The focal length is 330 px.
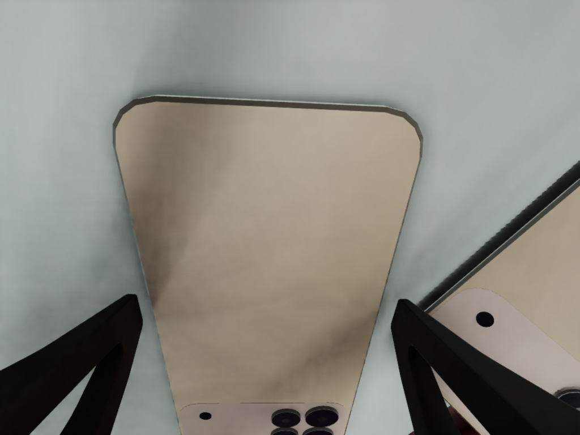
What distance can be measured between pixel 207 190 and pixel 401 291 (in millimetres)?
79

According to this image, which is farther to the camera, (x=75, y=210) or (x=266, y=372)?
(x=266, y=372)

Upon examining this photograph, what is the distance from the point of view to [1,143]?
0.286 ft

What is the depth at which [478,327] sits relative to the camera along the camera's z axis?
0.111 metres

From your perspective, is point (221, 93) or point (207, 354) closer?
point (221, 93)

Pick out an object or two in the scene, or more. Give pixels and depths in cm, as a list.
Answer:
- phone (322,193): 9.0 cm

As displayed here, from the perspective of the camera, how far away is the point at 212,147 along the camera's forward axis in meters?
0.082

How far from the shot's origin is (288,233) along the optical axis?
96 mm

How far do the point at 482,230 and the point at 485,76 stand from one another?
0.161 ft

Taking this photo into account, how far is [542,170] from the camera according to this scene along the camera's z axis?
0.097m

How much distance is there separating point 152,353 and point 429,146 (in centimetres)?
12.8

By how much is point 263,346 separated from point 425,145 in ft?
0.290

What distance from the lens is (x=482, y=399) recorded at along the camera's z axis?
0.069m

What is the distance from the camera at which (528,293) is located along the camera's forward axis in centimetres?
10.2

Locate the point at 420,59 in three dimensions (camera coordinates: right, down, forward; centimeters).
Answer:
(3.2, -3.9, 8.0)

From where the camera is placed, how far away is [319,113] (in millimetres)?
78

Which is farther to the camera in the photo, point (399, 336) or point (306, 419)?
point (306, 419)

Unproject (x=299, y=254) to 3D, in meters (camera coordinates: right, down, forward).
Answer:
(0.003, 0.011, 0.100)
